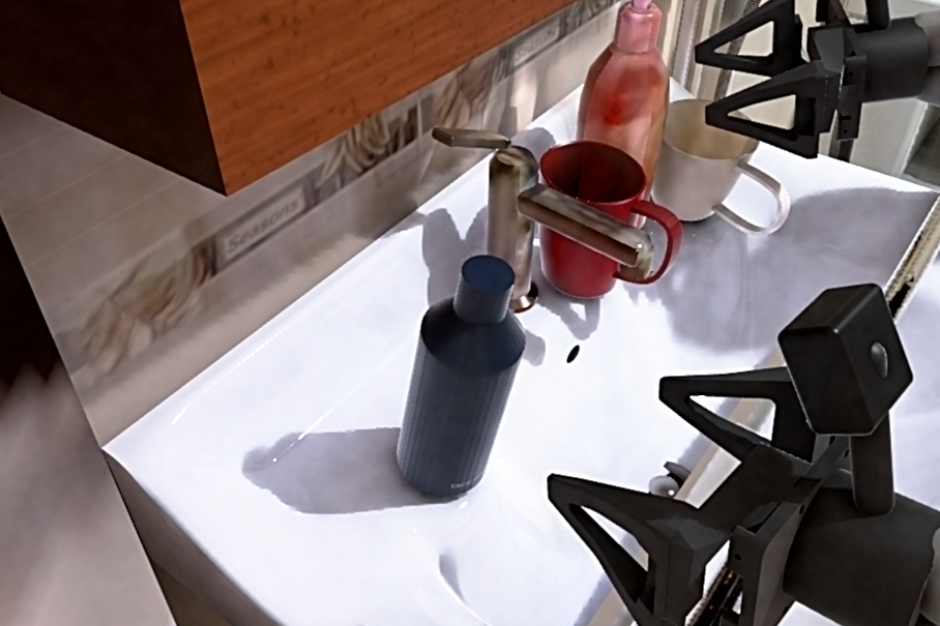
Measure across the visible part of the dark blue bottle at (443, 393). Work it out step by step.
Physical size ≈ 5.7 cm
Endpoints: (408, 385), (505, 409)
Apparent size = √((505 - 408)² + (409 - 385)²) = 100 px
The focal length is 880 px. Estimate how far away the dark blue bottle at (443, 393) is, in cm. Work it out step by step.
Depth = focal length × physical size / apparent size = 880 × 5.7 / 100 = 50.2 cm
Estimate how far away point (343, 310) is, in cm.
59.5
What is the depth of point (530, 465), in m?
0.636
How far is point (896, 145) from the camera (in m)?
1.400
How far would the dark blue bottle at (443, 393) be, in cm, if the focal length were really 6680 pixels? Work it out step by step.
Depth = focal length × physical size / apparent size = 6680 × 5.7 / 100 = 380.8 cm
